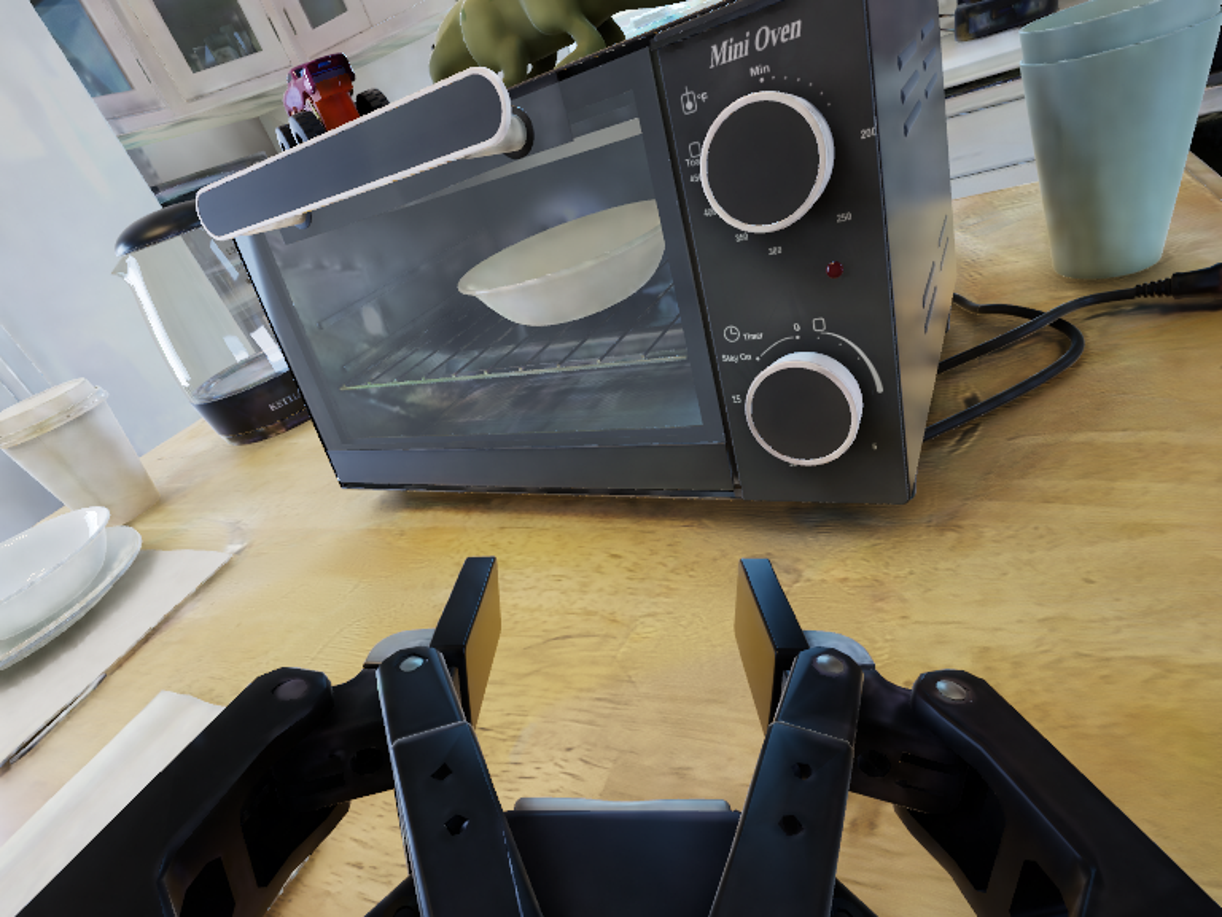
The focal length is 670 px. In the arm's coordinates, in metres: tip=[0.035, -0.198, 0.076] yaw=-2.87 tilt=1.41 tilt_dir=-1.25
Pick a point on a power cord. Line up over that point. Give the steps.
Power cord: at (1179, 285)
Going straight down, the gripper lands at: (707, 801)
Gap right in the image ≈ 0.284 m
Gap up in the image ≈ 0.220 m
Image right, in the arm's axes = (cos(yaw), sin(yaw)) = (cos(-2.87), sin(-2.87)) = (-0.963, -0.268)
Image up, in the arm's axes = (-sin(yaw), cos(yaw)) = (0.268, -0.963)
Move = gap right · image right + gap up · image up = 0.284 · (-0.963, -0.268) + 0.220 · (0.268, -0.963) = (-0.215, -0.288) m
Goal = tip + move = (0.035, -0.198) + (-0.215, -0.288) = (-0.180, -0.486) m
Length of the move = √((-0.215)² + (-0.288)²) = 0.359 m
Lined up before moving (within 0.02 m)? 0.359 ≥ 0.02, so no
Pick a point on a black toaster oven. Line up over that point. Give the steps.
Black toaster oven: at (747, 195)
Going straight down, the gripper lands at: (707, 801)
Gap right in the image ≈ 0.064 m
Gap up in the image ≈ 0.108 m
Image right, in the arm's axes = (cos(yaw), sin(yaw)) = (cos(-2.87), sin(-2.87)) = (-0.963, -0.268)
Image up, in the arm's axes = (-sin(yaw), cos(yaw)) = (0.268, -0.963)
Move = gap right · image right + gap up · image up = 0.064 · (-0.963, -0.268) + 0.108 · (0.268, -0.963) = (-0.033, -0.121) m
Goal = tip + move = (0.035, -0.198) + (-0.033, -0.121) = (0.002, -0.319) m
Length of the move = √((-0.033)² + (-0.121)²) = 0.125 m
Lined up before moving (within 0.02 m)? 0.125 ≥ 0.02, so no
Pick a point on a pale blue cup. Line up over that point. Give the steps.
Pale blue cup: at (1113, 164)
Going straight down, the gripper lands at: (707, 801)
Gap right in the image ≈ 0.281 m
Gap up in the image ≈ 0.271 m
Image right, in the arm's axes = (cos(yaw), sin(yaw)) = (cos(-2.87), sin(-2.87)) = (-0.963, -0.268)
Image up, in the arm's axes = (-sin(yaw), cos(yaw)) = (0.268, -0.963)
Move = gap right · image right + gap up · image up = 0.281 · (-0.963, -0.268) + 0.271 · (0.268, -0.963) = (-0.198, -0.336) m
Goal = tip + move = (0.035, -0.198) + (-0.198, -0.336) = (-0.163, -0.534) m
Length of the move = √((-0.198)² + (-0.336)²) = 0.390 m
Lined up before moving (within 0.02 m)? 0.390 ≥ 0.02, so no
